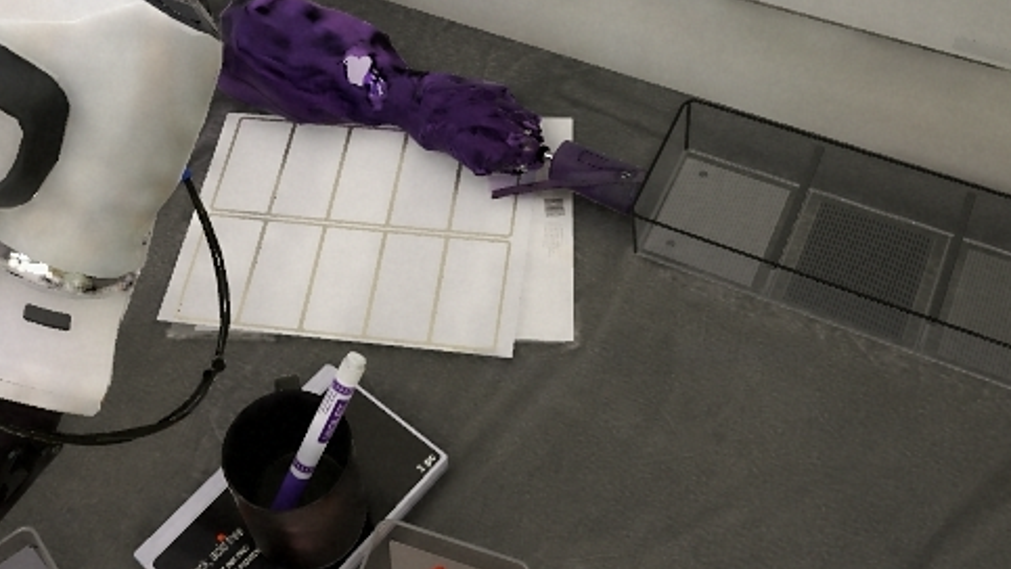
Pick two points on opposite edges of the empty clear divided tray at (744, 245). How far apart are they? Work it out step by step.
Physical span: about 13.7 cm
Edge pixels: (854, 334), (911, 165)
Span in the image = sqrt((911 - 854)^2 + (334 - 165)^2) = 178 px
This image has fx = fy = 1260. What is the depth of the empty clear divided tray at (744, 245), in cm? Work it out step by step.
Depth = focal length * physical span / span in the image = 1260 * 13.7 / 178 = 97.0 cm
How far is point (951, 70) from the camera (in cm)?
92.8
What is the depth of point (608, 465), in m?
0.876
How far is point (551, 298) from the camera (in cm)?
96.4
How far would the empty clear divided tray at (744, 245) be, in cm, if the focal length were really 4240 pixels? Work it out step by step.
Depth = focal length * physical span / span in the image = 4240 * 13.7 / 178 = 326.3 cm
